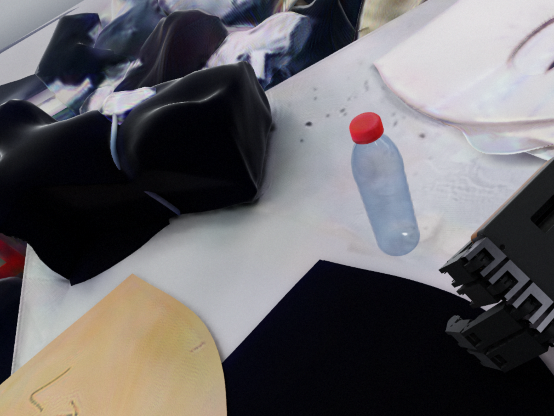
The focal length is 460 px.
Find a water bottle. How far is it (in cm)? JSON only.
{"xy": [383, 186], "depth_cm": 57.4}
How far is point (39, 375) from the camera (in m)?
0.797
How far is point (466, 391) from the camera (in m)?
0.524
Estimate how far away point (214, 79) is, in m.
0.831
